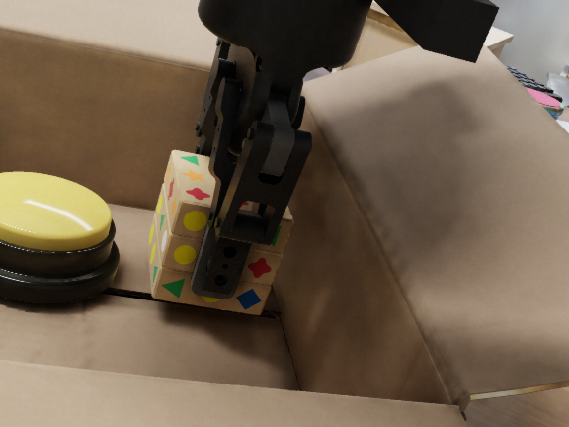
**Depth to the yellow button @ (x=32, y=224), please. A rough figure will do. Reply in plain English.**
Along the camera's viewing axis, the yellow button @ (x=32, y=224) is 40 cm out.

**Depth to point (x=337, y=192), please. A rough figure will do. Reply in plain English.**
Along the camera's viewing axis, point (x=337, y=192) is 41 cm out.

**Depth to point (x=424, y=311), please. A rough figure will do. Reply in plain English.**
Along the camera's viewing axis, point (x=424, y=311) is 31 cm out.

